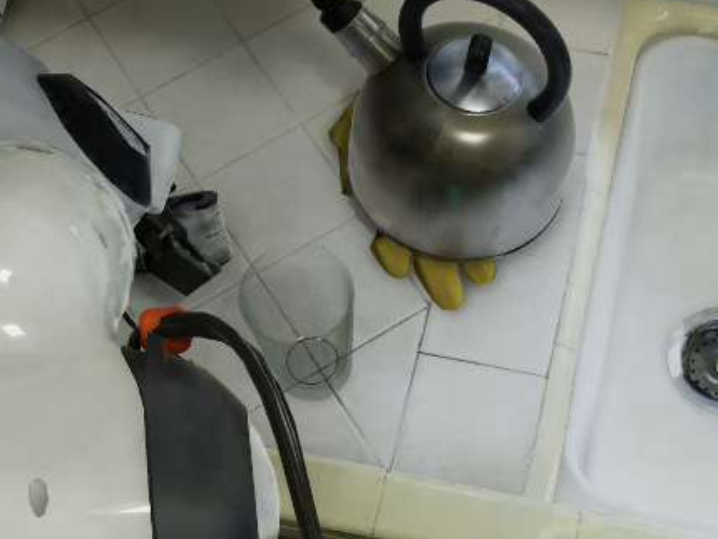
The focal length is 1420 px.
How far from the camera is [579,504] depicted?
112.9 cm

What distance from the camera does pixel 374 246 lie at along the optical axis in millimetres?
1221

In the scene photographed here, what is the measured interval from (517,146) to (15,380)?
2.108 feet

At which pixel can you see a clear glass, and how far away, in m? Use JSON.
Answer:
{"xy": [315, 364], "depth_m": 1.080}

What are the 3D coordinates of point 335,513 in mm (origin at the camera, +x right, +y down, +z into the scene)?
(-19, 192, 1111)

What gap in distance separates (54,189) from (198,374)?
4.17 inches

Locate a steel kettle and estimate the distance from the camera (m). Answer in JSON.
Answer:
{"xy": [459, 181], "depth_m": 1.120}

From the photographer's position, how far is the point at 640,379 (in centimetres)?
134.5

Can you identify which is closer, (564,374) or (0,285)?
(0,285)

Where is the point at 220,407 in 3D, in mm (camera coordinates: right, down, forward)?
(-53, 53, 542)

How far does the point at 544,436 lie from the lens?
44.79 inches

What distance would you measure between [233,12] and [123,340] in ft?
1.153

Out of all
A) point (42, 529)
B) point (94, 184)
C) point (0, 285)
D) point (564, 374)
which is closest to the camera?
point (42, 529)

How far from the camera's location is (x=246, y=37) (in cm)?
134.3

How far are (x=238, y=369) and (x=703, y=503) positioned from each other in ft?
1.467

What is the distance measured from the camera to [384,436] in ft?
3.762

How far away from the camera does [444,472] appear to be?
112.8 centimetres

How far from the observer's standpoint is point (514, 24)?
1.329m

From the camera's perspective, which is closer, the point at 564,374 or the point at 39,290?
the point at 39,290
